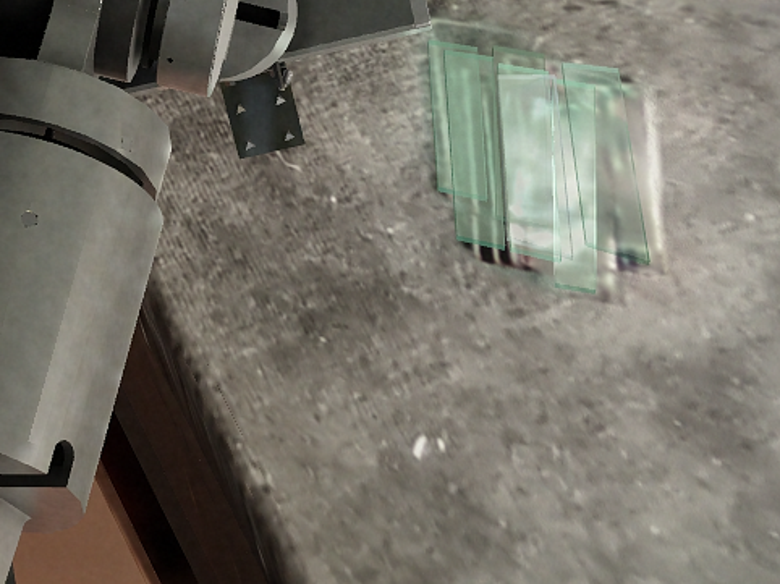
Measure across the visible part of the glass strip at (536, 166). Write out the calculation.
True size ~ 3.0 cm
Edge pixels: (502, 170), (564, 164)
Apparent size = sqrt((564 - 502)**2 + (170 - 164)**2) = 62 px
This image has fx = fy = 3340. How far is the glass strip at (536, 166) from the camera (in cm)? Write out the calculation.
Depth = focal length * true size / apparent size = 3340 * 3.0 / 62 = 161.6 cm
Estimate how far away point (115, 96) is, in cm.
106.5
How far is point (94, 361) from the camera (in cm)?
104.1
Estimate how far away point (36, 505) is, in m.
1.051
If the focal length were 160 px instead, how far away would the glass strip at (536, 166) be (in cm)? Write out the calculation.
Depth = focal length * true size / apparent size = 160 * 3.0 / 62 = 7.7 cm
